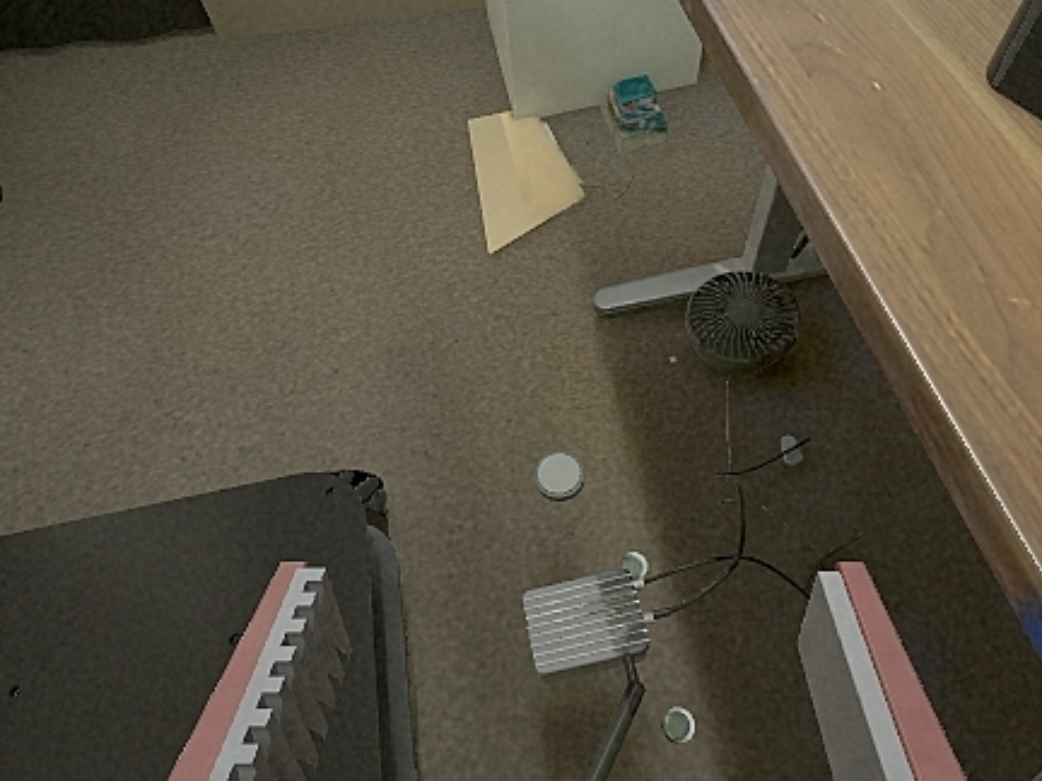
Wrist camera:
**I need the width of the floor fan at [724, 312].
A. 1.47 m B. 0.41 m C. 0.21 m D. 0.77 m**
C. 0.21 m

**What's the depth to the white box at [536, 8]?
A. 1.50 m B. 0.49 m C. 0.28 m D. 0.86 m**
A. 1.50 m

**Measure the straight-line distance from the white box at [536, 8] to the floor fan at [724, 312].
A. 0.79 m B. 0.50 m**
A. 0.79 m

